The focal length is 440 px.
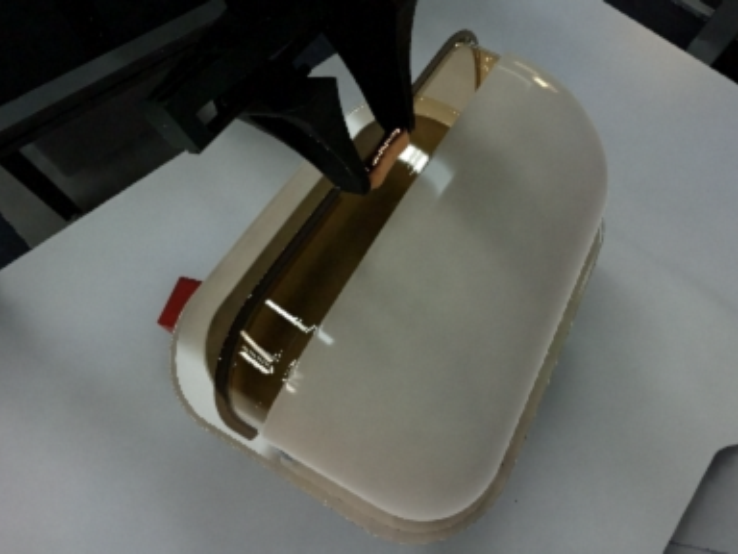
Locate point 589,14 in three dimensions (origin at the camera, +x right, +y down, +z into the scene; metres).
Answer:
(0.362, -0.430, 0.694)

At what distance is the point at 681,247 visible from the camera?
20.44 inches

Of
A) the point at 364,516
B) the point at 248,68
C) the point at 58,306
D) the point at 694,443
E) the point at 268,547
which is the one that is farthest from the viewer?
the point at 58,306

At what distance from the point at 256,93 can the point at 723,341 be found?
1.822ft

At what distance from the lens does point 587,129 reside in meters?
0.28

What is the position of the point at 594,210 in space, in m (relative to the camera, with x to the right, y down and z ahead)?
(0.159, -0.047, 0.297)

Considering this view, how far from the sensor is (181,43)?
0.58 m

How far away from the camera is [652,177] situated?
1.844 feet

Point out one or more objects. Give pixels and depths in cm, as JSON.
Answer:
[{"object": "box", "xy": [387, 295], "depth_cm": 21.4}]

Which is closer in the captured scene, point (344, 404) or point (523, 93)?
point (344, 404)

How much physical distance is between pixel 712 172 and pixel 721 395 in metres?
0.31

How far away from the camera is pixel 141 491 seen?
41.6 cm

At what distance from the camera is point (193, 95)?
0.16 m

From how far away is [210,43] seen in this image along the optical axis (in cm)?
18.7

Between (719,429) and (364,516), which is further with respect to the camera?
(719,429)

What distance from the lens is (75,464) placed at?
1.398 feet

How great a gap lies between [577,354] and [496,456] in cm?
27.1

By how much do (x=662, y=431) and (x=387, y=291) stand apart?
0.40 metres
